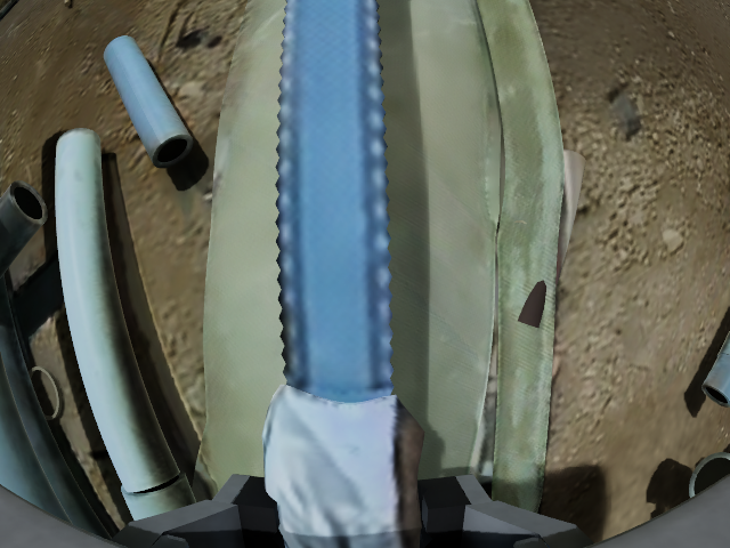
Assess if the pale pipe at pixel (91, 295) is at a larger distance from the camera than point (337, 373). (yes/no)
yes
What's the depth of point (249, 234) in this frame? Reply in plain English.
Depth: 0.143 m.
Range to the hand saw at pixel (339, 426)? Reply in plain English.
I'd estimate 0.066 m.
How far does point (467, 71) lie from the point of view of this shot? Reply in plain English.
The depth is 0.138 m.
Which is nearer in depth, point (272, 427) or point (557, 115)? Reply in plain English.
Point (272, 427) sits closer.
